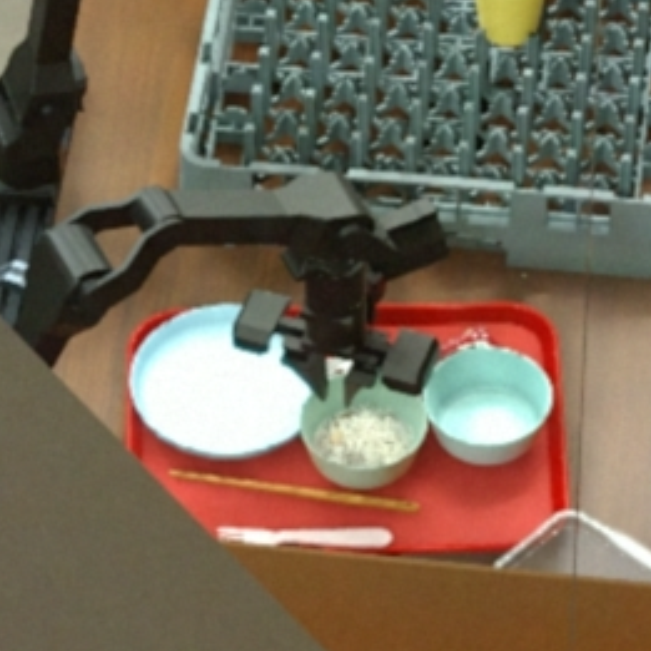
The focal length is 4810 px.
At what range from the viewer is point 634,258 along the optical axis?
464.1cm

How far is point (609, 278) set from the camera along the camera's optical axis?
15.288 ft

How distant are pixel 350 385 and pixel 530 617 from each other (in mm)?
1005

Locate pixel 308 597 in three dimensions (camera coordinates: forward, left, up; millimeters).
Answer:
(3432, 12, -194)

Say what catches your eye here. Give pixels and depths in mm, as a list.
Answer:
- light blue bowl (470,412): 4539 mm
- white plastic fork (357,540): 4433 mm

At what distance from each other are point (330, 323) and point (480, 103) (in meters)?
0.49

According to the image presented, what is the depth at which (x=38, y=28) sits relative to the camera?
179.50 inches

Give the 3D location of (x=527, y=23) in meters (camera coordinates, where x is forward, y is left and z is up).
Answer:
(4.738, -0.199, 0.297)

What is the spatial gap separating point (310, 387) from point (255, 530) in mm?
141

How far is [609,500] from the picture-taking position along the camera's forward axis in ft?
14.69

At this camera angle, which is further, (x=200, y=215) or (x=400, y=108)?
(x=400, y=108)

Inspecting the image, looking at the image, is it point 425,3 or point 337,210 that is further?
point 425,3

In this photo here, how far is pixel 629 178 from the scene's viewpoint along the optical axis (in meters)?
4.65

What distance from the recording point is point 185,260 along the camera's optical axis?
184.30 inches

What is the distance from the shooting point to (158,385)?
14.975ft

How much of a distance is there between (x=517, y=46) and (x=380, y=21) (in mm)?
177

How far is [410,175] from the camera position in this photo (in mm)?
4611
